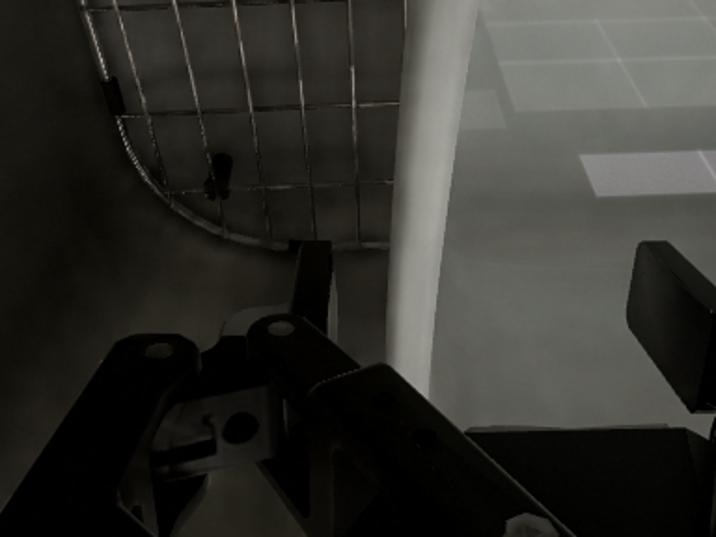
- How far off is the sink bottom grid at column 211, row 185 from the hand's fingertips? Round it.
- 28 cm
- How far ahead of the fingertips is pixel column 84, row 155, measured along the gripper's pointing direction? Round it.
- 21 cm
- Tell me the sideways offset of pixel column 84, row 155 relative to the end effector. Round it.
- 16 cm left
